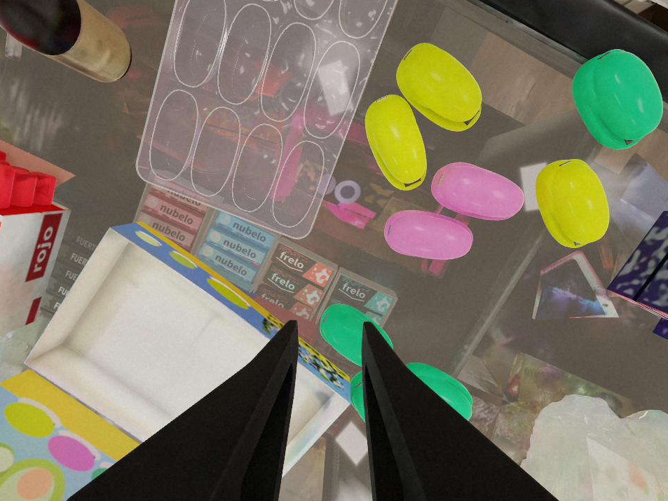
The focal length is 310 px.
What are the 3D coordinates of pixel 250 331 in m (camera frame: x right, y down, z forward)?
(-0.064, 0.062, 0.238)

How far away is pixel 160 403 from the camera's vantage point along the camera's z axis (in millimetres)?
253

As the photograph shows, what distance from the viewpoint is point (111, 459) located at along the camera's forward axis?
0.206 m

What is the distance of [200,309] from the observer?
236mm

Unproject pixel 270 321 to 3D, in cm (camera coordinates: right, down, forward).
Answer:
(-4.6, 5.2, 22.6)

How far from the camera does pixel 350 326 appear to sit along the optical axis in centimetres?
20.8

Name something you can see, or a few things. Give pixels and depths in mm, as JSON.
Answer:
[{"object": "clear plastic tray", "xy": [287, 64], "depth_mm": 200}, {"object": "pink oval block", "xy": [434, 238], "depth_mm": 192}, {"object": "green oval case", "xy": [634, 107], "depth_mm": 174}, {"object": "yellow oval block", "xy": [404, 140], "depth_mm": 181}, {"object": "brown bottle", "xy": [78, 38], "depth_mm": 161}]

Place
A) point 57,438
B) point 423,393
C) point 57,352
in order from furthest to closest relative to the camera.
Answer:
point 57,352 > point 57,438 > point 423,393

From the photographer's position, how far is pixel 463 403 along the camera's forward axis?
21.8 centimetres

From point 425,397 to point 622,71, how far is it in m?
0.220

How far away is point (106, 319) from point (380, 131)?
24.6 centimetres

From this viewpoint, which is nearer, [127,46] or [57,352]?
[127,46]

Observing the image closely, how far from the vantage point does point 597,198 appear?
18.4cm

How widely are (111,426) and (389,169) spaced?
0.868 feet

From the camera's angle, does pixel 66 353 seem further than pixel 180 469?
Yes

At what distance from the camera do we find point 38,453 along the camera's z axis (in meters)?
0.184

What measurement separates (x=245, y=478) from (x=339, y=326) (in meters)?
0.128

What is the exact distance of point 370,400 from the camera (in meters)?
0.097
